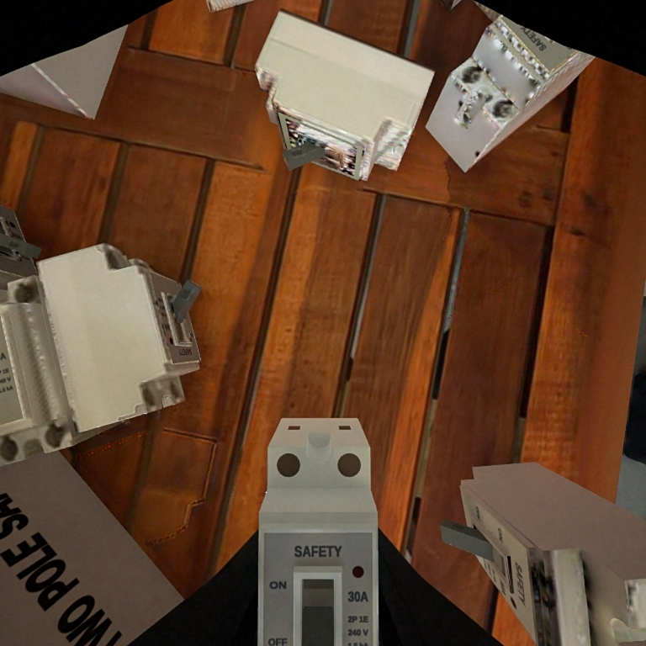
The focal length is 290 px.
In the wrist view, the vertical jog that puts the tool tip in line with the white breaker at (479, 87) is 18.5 centimeters up.
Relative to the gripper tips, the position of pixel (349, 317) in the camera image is higher.
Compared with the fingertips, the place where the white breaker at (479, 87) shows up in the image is higher.
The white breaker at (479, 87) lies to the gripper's right.
